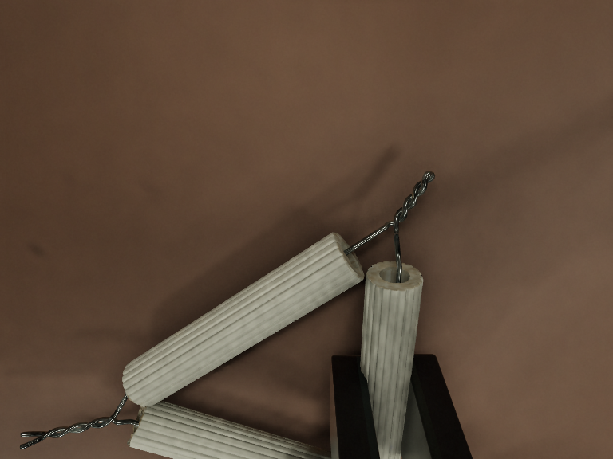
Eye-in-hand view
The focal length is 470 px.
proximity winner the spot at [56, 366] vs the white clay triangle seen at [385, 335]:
the white clay triangle seen at [385, 335]
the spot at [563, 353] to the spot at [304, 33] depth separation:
3.0cm
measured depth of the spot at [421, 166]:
8.8cm
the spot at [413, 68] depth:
8.1cm
